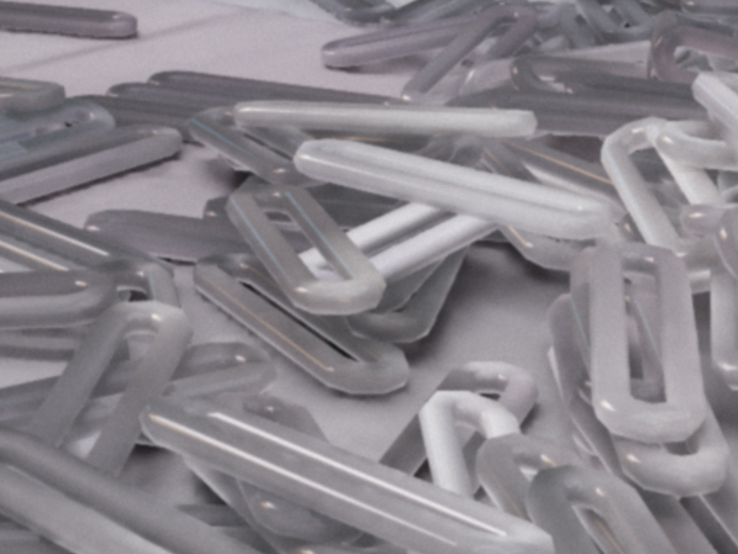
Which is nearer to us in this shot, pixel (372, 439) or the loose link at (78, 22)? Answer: Pixel (372, 439)
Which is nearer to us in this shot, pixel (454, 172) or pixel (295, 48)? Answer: Pixel (454, 172)
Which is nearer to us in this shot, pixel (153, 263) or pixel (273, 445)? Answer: Pixel (273, 445)
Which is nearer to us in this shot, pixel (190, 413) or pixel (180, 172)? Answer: Pixel (190, 413)
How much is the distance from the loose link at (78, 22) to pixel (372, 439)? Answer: 255 mm
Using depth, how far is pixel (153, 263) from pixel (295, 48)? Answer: 194 mm
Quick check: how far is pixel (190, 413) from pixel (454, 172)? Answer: 114 mm
